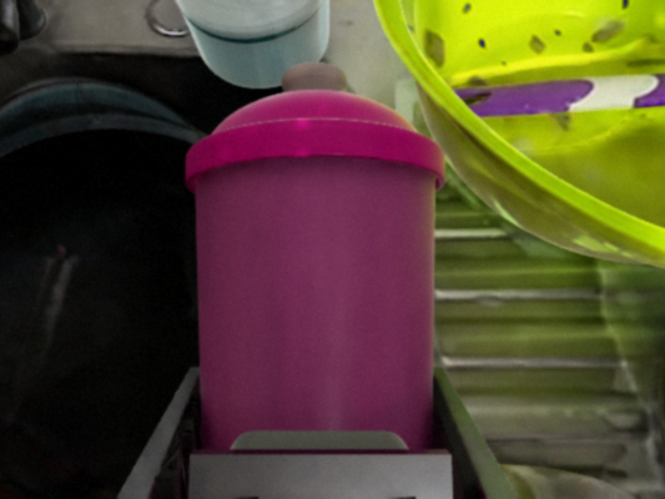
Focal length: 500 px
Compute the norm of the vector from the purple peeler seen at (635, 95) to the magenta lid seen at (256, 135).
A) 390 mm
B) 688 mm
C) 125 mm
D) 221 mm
D
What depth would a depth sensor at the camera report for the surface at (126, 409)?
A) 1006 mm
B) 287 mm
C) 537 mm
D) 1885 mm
B
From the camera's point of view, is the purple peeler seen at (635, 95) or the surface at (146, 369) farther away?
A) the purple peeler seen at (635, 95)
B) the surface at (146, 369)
B
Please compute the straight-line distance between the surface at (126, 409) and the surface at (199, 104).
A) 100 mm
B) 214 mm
B
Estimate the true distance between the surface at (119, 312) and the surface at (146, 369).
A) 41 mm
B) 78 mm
A
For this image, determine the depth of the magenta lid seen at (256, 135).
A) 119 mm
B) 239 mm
A
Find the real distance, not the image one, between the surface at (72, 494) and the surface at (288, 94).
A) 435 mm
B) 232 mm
B
